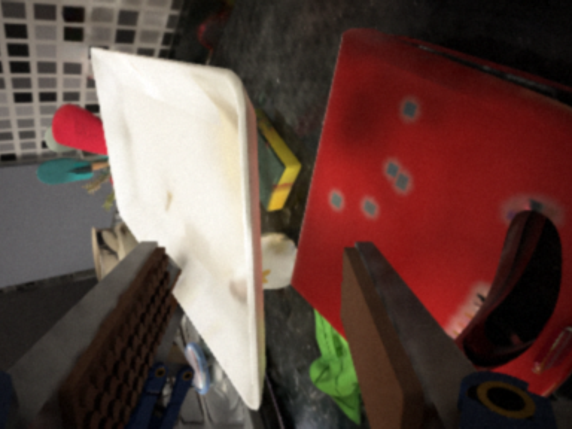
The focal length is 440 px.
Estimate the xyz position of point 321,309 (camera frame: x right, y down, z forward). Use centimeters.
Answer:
(2.8, 7.6, 35.3)

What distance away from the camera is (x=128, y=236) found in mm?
538

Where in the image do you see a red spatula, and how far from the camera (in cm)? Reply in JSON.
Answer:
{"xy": [72, 116], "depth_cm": 55.5}

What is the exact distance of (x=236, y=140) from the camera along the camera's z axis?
16.0 centimetres

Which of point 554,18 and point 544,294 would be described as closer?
point 554,18

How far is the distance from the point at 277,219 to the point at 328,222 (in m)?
0.240

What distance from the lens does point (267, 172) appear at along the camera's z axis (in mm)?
507

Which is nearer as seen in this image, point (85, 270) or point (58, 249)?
point (58, 249)

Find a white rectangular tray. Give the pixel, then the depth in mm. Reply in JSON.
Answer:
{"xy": [201, 225], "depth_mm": 218}

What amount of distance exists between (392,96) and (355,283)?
0.614ft

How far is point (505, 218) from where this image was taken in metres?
0.229

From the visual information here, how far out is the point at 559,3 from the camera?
252 mm

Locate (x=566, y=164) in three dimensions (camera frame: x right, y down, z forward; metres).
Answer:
(0.128, -0.023, 0.202)

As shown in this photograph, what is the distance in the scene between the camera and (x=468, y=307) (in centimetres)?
25.7

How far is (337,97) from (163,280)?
0.713 feet

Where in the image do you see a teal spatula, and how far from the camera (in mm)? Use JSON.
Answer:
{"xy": [73, 173], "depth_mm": 644}

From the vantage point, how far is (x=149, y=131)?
267 mm

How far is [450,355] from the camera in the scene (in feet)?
0.217

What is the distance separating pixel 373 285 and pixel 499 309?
0.268m
